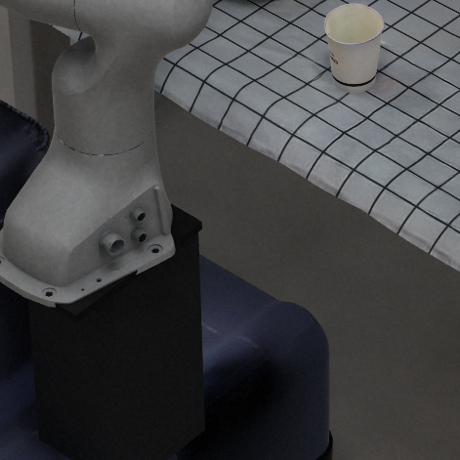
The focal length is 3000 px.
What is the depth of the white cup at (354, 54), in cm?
353.3
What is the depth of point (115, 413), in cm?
342.9
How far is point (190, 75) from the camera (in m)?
3.606
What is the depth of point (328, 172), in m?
3.478
